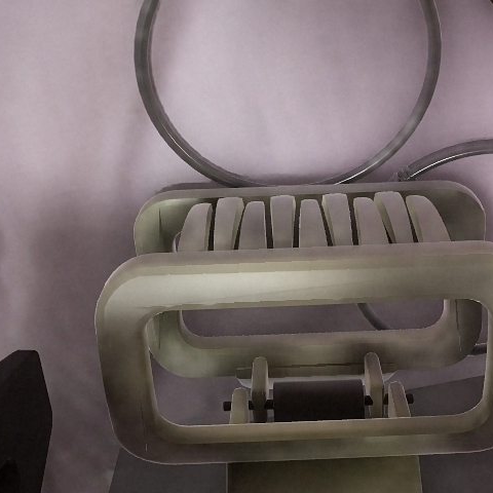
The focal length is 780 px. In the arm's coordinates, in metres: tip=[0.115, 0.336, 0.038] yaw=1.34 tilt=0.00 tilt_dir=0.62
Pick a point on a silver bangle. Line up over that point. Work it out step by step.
Silver bangle: at (159, 121)
Spot straight below the gripper: (304, 253)
Error right in the image: about -0.023 m
Error up in the image: about 0.027 m
Image right, in the arm's axes = (cos(yaw), sin(yaw)) = (cos(1.34), sin(1.34)) = (0.229, 0.973)
Image up, in the arm's axes = (-sin(yaw), cos(yaw)) = (-0.973, 0.229)
Move = error right * image right + error up * image up = -0.023 * (0.229, 0.973) + 0.027 * (-0.973, 0.229) = (-0.032, -0.016) m
Goal = tip + move = (0.115, 0.336) + (-0.032, -0.016) = (0.083, 0.320) m
Distance to move = sqrt((-0.032)^2 + (-0.016)^2) = 0.036 m
Lined up already (within 0.02 m)? 0.036 >= 0.02, so no
